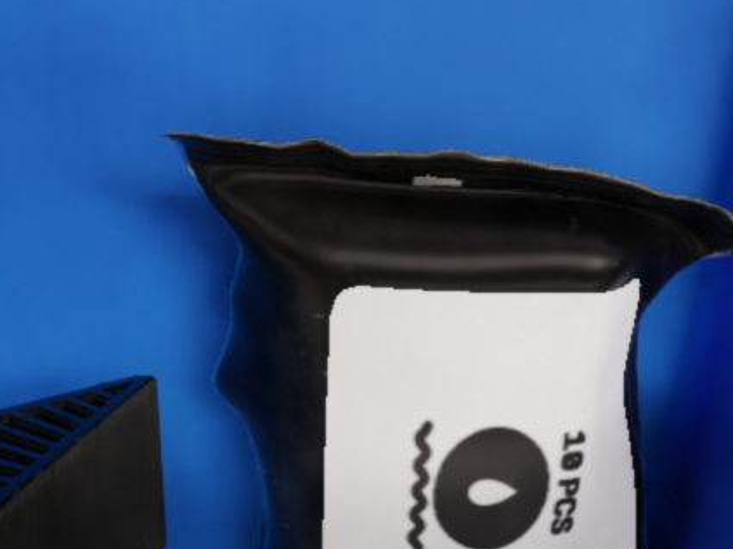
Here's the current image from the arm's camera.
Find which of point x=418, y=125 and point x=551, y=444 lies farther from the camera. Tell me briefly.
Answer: Point x=418, y=125 is more distant.
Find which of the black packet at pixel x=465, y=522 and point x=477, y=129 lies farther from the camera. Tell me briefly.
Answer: Point x=477, y=129 is more distant.
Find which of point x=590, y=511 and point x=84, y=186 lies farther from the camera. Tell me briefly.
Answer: Point x=84, y=186 is more distant.
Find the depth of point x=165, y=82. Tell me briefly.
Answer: Roughly 6.8 in from the viewpoint.
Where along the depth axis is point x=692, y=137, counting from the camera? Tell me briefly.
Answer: The camera is 7.1 in from point x=692, y=137.
